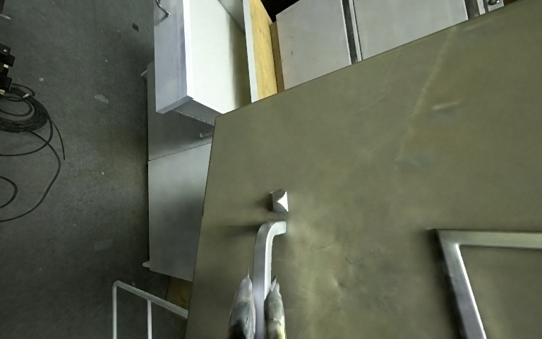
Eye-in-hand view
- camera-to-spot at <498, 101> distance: 9 cm
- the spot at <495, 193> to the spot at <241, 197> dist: 16 cm
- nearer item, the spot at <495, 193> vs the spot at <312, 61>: The spot at <495, 193>
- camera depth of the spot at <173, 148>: 85 cm
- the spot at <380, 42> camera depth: 57 cm
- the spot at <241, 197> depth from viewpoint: 16 cm
